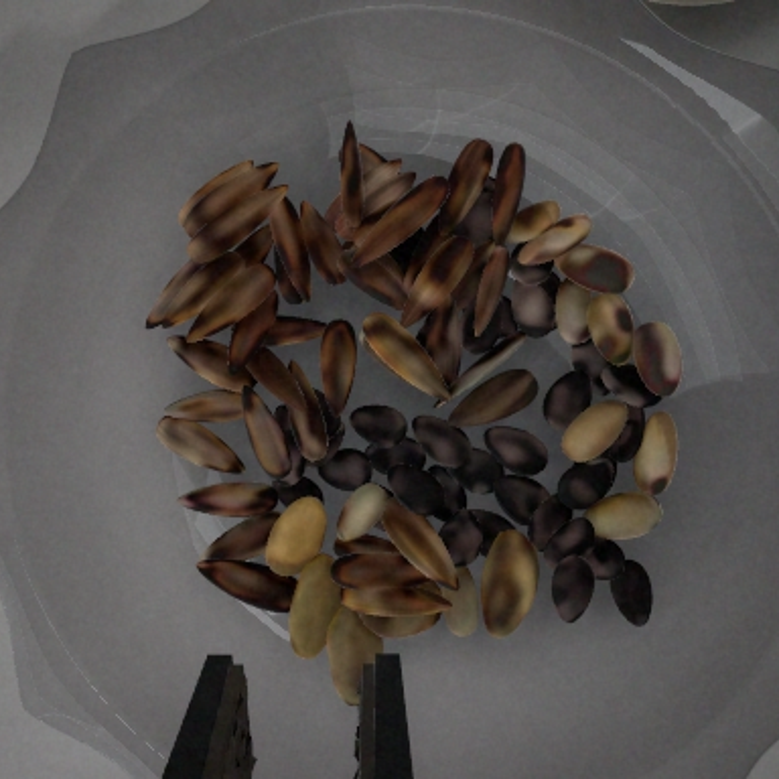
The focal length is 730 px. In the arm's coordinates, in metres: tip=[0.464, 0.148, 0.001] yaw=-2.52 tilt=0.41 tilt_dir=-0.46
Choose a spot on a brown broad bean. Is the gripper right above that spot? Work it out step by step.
Brown broad bean: at (512, 581)
Going straight down, the gripper lands at: (364, 617)
Gap right in the image ≈ 0.033 m
Gap up in the image ≈ 0.011 m
Image right, in the arm's axes = (cos(yaw), sin(yaw)) = (cos(-2.52), sin(-2.52)) = (-0.813, -0.582)
Image up, in the arm's axes = (-sin(yaw), cos(yaw)) = (0.582, -0.813)
Move = gap right × image right + gap up × image up = 0.033 × (-0.813, -0.582) + 0.011 × (0.582, -0.813) = (-0.020, -0.028) m
Goal = tip + move = (0.464, 0.148) + (-0.020, -0.028) = (0.444, 0.120) m
Length of the move = √((-0.020)² + (-0.028)²) = 0.034 m
Lined up (within 0.02 m)? 0.034 ≥ 0.02, so no
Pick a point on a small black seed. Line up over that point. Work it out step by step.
Small black seed: at (629, 589)
Going straight down, the gripper lands at: (364, 617)
Gap right in the image ≈ 0.058 m
Gap up in the image ≈ 0.011 m
Image right, in the arm's axes = (cos(yaw), sin(yaw)) = (cos(-2.52), sin(-2.52)) = (-0.813, -0.582)
Image up, in the arm's axes = (-sin(yaw), cos(yaw)) = (0.582, -0.813)
Move = gap right × image right + gap up × image up = 0.058 × (-0.813, -0.582) + 0.011 × (0.582, -0.813) = (-0.041, -0.043) m
Goal = tip + move = (0.464, 0.148) + (-0.041, -0.043) = (0.423, 0.105) m
Length of the move = √((-0.041)² + (-0.043)²) = 0.059 m
Lined up before the move (within 0.02 m)? 0.059 ≥ 0.02, so no
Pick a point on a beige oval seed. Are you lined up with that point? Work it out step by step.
Beige oval seed: at (575, 319)
Going straight down, the gripper lands at: (364, 617)
Gap right in the image ≈ 0.046 m
Gap up in the image ≈ 0.069 m
Image right, in the arm's axes = (cos(yaw), sin(yaw)) = (cos(-2.52), sin(-2.52)) = (-0.813, -0.582)
Image up, in the arm's axes = (-sin(yaw), cos(yaw)) = (0.582, -0.813)
Move = gap right × image right + gap up × image up = 0.046 × (-0.813, -0.582) + 0.069 × (0.582, -0.813) = (0.003, -0.083) m
Goal = tip + move = (0.464, 0.148) + (0.003, -0.083) = (0.467, 0.065) m
Length of the move = √(0.003² + (-0.083)²) = 0.083 m
Lined up (within 0.02 m)? 0.083 ≥ 0.02, so no
